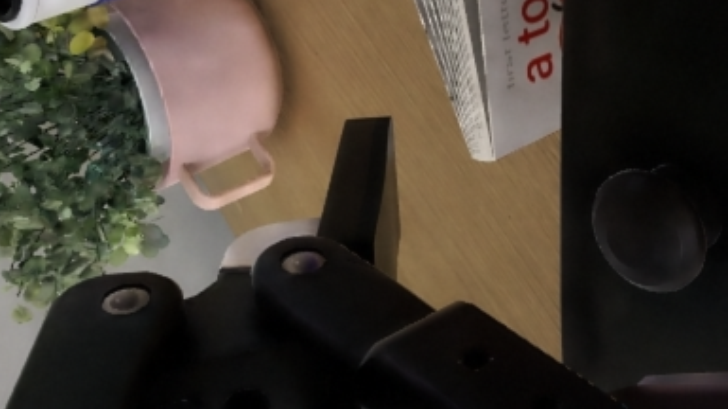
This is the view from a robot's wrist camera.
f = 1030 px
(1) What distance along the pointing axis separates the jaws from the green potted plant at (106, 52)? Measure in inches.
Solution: 14.1 in.
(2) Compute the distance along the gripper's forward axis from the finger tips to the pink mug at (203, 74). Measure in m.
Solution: 0.382 m.
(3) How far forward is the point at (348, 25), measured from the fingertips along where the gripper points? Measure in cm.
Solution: 38.0 cm.
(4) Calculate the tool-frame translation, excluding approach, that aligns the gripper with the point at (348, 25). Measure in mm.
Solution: 96 mm to the left, 123 mm down.
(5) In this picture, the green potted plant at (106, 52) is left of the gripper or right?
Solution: Left.
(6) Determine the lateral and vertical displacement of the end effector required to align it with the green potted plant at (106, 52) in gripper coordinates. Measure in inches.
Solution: 8.8 in to the left, 5.1 in down.
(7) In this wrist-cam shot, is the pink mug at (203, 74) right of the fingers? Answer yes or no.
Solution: No.
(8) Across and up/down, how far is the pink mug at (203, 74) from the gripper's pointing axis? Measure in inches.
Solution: 7.1 in to the left, 6.1 in down.
